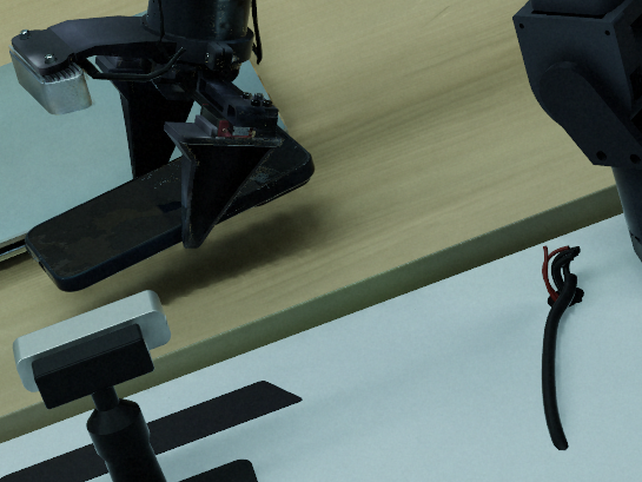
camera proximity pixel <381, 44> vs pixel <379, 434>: pixel <379, 434>
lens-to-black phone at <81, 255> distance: 1.47 meters
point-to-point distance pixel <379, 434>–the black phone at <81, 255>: 0.24 meters
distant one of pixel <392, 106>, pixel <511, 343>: pixel <392, 106>
